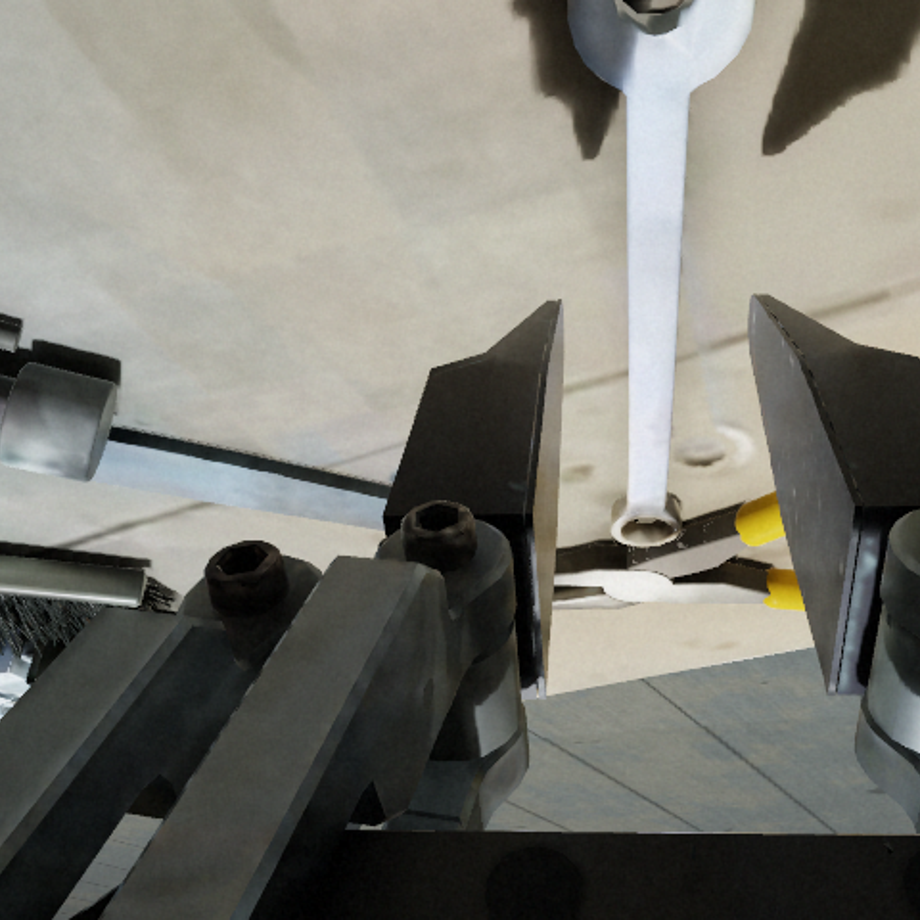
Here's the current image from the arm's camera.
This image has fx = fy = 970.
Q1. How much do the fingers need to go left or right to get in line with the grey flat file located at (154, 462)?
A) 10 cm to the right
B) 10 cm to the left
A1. B

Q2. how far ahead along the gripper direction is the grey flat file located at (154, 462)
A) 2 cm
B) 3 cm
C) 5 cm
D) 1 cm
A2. C

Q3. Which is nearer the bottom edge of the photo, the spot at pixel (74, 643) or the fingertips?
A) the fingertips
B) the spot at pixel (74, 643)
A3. B

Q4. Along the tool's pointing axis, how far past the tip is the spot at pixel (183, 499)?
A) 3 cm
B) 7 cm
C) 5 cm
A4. B

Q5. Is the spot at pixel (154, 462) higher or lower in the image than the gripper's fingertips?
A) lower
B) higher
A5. A

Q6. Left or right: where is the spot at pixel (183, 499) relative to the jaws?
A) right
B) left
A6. B

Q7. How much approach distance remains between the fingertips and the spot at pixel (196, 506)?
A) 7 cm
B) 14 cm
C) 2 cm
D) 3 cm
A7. A

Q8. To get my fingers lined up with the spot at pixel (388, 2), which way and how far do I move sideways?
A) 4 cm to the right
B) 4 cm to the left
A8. B

